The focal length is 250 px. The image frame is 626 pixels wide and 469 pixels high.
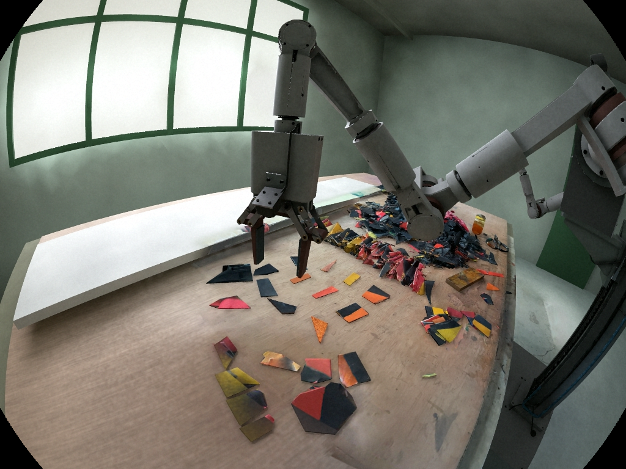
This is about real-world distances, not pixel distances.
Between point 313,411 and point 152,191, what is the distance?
6.618 ft

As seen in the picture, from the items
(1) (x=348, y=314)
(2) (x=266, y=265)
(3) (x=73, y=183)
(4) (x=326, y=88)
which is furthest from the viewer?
(3) (x=73, y=183)

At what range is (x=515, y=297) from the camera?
563mm

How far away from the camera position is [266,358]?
0.348 meters

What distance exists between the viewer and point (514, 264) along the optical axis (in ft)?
2.518

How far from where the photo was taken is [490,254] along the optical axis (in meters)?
0.768

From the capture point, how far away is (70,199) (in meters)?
1.172

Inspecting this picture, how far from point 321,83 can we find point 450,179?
0.826ft

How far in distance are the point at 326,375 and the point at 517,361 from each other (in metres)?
0.964

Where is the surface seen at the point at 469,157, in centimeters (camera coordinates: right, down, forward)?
(25.4, -12.6, 33.2)

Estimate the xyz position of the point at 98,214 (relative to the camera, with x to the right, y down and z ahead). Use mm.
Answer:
(-1651, -153, 1392)

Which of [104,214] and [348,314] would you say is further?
[104,214]

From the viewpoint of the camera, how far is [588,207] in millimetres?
306

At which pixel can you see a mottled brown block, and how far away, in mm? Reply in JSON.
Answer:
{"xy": [471, 276], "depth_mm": 602}

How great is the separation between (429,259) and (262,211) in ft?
1.923

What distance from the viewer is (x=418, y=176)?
0.422 meters

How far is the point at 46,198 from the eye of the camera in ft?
3.295

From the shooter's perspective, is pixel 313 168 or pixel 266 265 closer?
pixel 313 168
